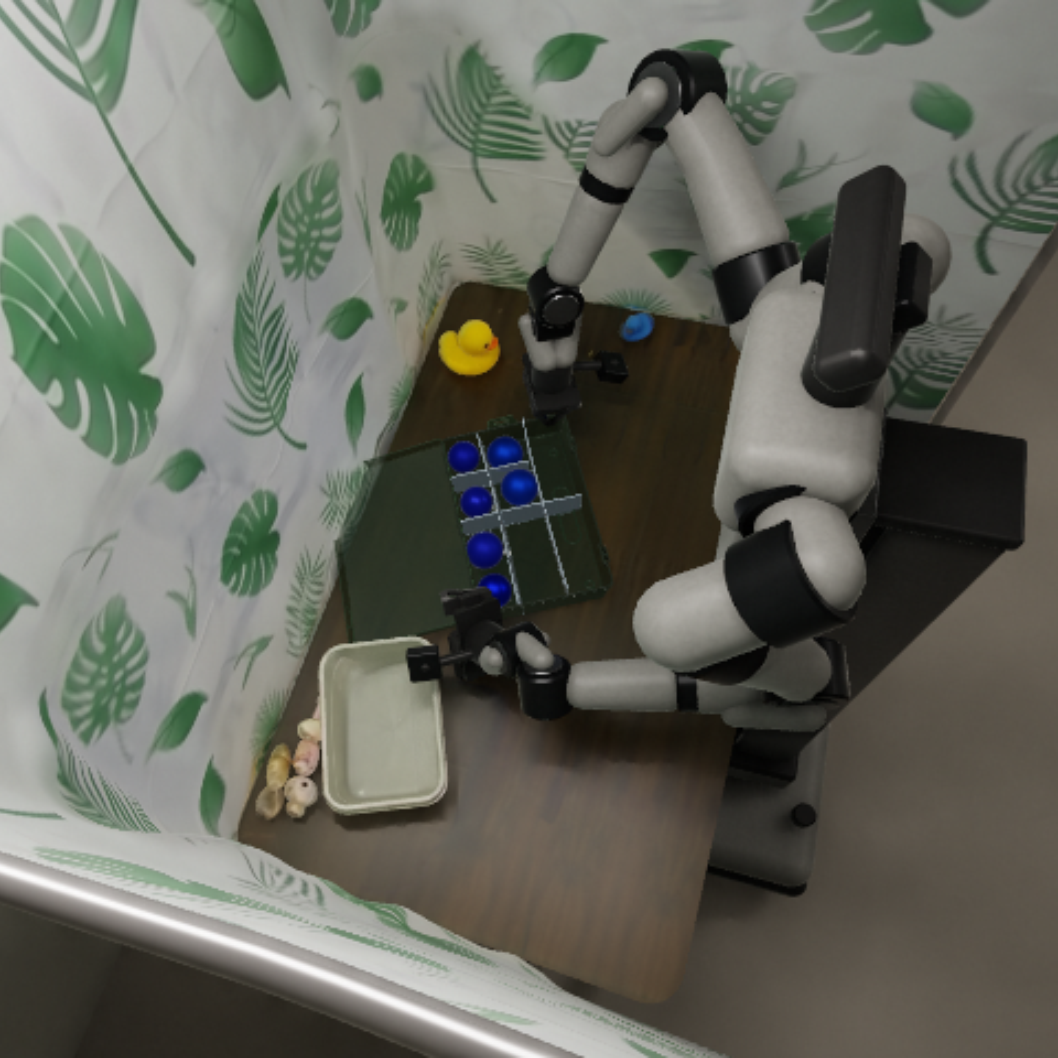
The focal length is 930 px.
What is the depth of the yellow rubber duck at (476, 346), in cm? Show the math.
Physical span ≈ 9.1 cm
Edge pixels: (445, 362), (495, 337)
Apparent span = √((495 − 445)² + (362 − 337)²) = 56 px
Distance = focal length × physical span ÷ apparent span = 930 × 9.1 ÷ 56 = 151.1 cm
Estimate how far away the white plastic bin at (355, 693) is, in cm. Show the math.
Physical span ≈ 22.8 cm
Edge pixels: (372, 641), (387, 811)
Apparent span = √((387 − 372)² + (811 − 641)²) = 171 px
Distance = focal length × physical span ÷ apparent span = 930 × 22.8 ÷ 171 = 124.0 cm
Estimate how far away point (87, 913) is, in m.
0.311
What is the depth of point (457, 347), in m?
1.502
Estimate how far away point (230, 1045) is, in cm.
181.9
